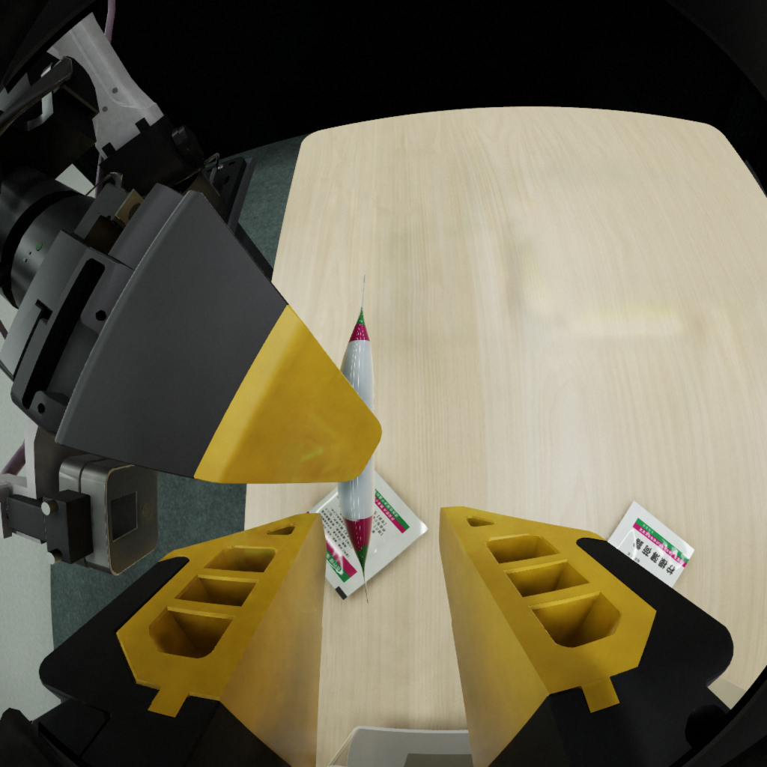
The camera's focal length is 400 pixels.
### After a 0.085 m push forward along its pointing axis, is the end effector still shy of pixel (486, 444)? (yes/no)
yes

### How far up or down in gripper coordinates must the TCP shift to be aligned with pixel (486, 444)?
0.085 m down

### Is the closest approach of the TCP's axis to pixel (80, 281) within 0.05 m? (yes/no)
no

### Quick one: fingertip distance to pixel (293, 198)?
0.413 m

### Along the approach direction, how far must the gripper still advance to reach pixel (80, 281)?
0.006 m

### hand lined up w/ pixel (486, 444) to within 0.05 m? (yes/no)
no

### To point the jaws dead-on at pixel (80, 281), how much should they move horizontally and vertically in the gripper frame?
0.068 m left and 0.062 m up

